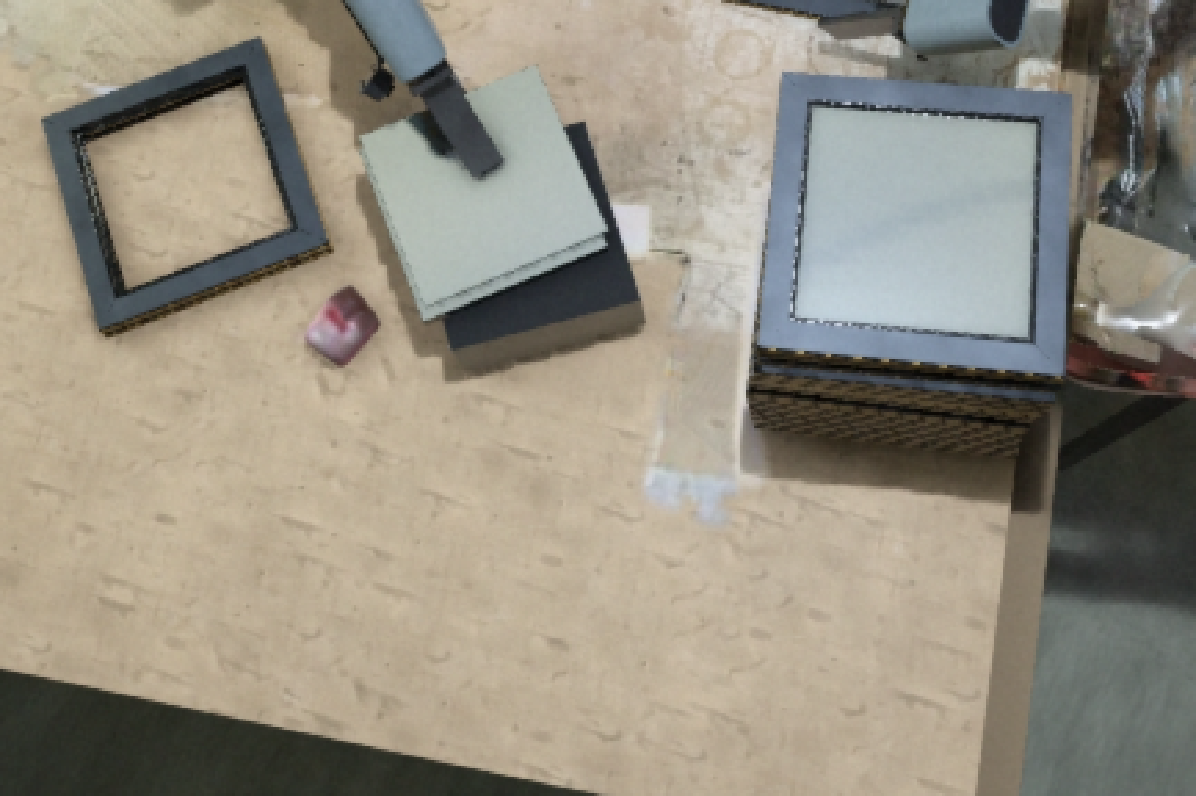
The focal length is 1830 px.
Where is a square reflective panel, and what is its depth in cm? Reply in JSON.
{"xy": [457, 239], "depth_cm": 148.3}
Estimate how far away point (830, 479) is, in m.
1.47
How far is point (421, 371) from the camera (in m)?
1.54
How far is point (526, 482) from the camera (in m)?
1.50
